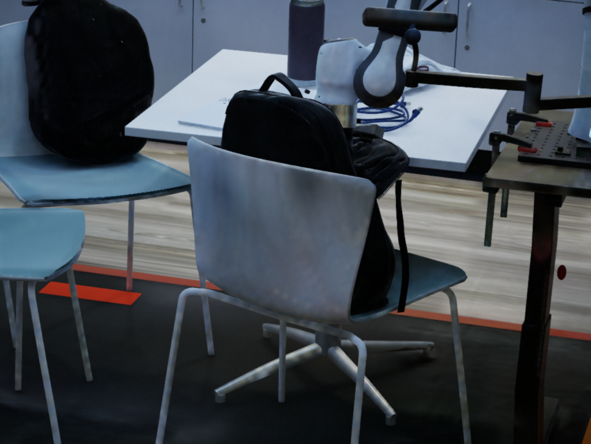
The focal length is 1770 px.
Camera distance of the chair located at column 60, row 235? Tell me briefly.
Somewhere near 4.01 m.

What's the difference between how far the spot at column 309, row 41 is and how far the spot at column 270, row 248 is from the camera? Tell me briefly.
Just about 0.66 m.

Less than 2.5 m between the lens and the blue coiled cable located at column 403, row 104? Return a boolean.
False

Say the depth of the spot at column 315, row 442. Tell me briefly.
4.07 m.

